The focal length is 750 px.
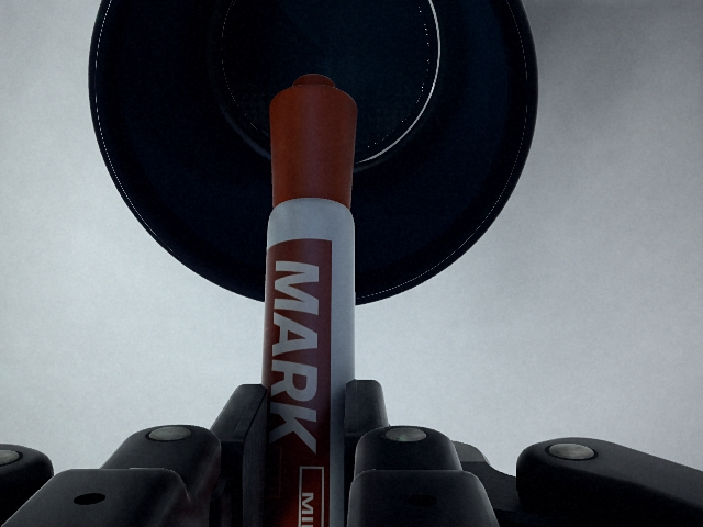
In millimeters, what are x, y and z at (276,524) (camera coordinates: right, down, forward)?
(-12, 41, 118)

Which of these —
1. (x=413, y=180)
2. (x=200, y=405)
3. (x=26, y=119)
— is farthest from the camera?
(x=200, y=405)

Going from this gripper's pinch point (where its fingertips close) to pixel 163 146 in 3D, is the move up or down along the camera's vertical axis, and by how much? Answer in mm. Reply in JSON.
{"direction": "up", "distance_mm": 62}

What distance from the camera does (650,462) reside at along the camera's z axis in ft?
0.263

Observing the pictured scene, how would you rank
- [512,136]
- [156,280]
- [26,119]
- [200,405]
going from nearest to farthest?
[512,136] → [26,119] → [156,280] → [200,405]

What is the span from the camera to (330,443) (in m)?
0.122

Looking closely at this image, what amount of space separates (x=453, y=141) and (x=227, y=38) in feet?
0.261

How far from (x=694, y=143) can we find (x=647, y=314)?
0.068m

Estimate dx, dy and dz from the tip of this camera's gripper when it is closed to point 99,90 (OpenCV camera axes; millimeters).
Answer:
(-48, -69, 30)

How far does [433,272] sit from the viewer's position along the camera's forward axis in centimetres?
18.2

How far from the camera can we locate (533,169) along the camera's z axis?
26.8 cm

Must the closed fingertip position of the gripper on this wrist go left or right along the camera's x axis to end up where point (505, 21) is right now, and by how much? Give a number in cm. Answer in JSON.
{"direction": "right", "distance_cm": 4.1}

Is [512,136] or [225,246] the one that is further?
[225,246]

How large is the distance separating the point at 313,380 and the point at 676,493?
0.065 meters

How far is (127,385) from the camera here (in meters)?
0.306

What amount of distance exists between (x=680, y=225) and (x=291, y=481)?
0.210 m

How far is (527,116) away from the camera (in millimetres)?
167

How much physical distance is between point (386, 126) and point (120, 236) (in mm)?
108

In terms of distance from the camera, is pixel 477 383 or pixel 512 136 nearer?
pixel 512 136

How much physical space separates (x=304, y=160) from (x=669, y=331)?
0.687ft

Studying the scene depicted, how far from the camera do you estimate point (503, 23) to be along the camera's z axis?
16.2 cm

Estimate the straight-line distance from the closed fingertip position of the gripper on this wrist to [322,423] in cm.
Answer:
1.3

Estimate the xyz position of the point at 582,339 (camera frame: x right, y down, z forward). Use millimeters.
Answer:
(91, 30, 296)

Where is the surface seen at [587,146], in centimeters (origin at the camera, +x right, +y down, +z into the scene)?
(8.3, -4.1, 26.4)

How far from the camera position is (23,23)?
0.817 ft

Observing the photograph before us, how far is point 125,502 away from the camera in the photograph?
0.194 ft
